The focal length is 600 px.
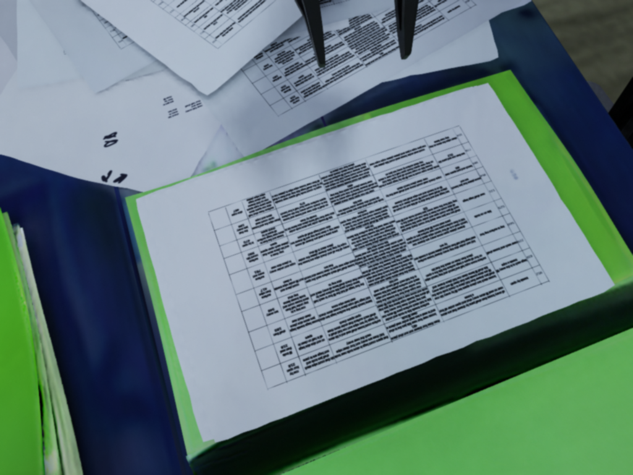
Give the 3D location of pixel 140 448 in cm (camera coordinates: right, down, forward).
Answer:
(-12.9, 15.4, 43.7)

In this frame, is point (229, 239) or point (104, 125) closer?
point (229, 239)

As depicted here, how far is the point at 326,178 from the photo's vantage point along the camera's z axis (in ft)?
1.699

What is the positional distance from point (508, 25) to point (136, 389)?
0.478m

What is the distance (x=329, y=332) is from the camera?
0.461 m

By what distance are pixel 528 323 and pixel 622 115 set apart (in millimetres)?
631

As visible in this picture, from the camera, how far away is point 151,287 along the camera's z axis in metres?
0.486

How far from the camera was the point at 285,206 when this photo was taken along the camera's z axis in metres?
0.508

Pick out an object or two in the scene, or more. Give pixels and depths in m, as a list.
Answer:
- white paper sheet (39, 61): 0.590 m
- green folder (494, 404): 0.416 m

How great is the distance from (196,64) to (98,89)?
9.7 centimetres

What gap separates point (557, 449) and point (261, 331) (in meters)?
0.221

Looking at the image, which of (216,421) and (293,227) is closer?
(216,421)

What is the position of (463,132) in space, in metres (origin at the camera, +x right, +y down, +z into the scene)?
(0.131, -0.094, 0.532)

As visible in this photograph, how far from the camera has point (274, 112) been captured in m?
0.555

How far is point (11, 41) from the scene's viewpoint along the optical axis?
1.976 ft

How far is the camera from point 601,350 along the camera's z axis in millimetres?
434

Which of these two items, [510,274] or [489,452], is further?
[510,274]

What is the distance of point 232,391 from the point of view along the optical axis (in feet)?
1.462
